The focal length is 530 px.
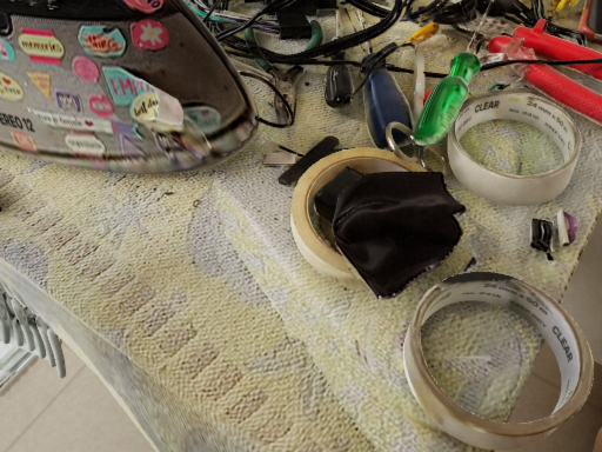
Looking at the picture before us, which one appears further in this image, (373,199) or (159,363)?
(373,199)

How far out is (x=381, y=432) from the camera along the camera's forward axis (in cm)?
28.4

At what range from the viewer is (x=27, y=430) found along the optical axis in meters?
1.074

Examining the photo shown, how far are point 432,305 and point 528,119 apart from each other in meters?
0.194

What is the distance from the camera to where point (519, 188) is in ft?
1.168

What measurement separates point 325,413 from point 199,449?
0.092m

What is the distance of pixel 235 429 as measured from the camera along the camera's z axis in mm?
286

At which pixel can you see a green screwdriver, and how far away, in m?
[435, 106], 0.371 m

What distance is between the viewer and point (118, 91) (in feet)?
1.097

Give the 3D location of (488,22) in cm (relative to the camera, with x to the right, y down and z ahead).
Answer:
(16.7, -18.1, 47.3)

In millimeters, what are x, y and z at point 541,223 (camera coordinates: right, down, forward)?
(160, -2, 353)

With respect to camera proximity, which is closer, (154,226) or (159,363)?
(159,363)

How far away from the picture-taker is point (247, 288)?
1.099ft

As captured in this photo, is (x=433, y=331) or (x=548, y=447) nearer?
(x=433, y=331)

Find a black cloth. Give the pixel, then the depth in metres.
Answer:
[388, 240], 0.322 metres

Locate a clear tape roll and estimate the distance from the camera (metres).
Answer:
[497,436], 0.257 metres

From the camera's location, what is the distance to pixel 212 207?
1.223 feet

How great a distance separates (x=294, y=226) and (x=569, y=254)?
18.0 centimetres

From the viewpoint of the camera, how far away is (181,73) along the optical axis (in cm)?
32.8

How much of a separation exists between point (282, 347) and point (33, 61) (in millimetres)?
233
